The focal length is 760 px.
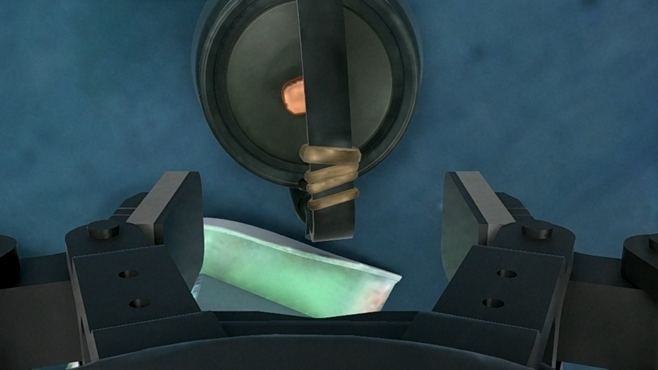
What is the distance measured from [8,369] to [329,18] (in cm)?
12.6

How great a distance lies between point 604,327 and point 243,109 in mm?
177

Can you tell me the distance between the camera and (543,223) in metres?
0.123

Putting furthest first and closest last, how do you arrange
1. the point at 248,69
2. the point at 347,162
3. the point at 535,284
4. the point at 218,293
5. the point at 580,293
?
the point at 218,293
the point at 248,69
the point at 347,162
the point at 580,293
the point at 535,284

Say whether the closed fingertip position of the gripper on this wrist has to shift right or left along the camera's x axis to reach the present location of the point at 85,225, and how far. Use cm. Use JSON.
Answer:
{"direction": "left", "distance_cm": 3.9}

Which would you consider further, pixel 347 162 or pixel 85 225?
pixel 347 162

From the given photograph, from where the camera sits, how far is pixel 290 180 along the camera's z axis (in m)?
0.280

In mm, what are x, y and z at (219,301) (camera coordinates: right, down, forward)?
(-48, 51, 334)

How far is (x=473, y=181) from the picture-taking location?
15.4cm

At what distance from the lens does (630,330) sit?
0.116m

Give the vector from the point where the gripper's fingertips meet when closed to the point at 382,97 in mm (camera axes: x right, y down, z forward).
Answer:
(20, -39, 106)

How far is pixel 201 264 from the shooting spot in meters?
0.167

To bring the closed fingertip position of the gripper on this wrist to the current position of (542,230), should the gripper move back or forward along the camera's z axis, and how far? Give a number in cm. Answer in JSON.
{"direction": "back", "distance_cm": 4.6}

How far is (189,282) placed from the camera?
15.4 cm

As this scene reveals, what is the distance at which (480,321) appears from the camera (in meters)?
0.077

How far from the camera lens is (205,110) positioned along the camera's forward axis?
0.271m

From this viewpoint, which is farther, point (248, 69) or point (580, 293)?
point (248, 69)

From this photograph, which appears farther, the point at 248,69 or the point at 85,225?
the point at 248,69

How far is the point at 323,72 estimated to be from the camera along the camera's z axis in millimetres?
210

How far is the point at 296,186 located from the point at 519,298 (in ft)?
0.643

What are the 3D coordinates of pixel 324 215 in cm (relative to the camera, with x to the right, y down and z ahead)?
(-0.1, 0.9, 22.4)

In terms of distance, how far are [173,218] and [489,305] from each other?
6.9cm

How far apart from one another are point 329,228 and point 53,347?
11.8 cm

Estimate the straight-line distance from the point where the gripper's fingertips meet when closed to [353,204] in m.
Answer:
0.059

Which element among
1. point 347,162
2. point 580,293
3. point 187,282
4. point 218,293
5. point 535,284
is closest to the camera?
point 535,284

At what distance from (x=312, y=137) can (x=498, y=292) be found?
0.131 meters

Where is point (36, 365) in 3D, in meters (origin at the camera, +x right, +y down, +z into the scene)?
(-0.046, 0.028, 0.119)
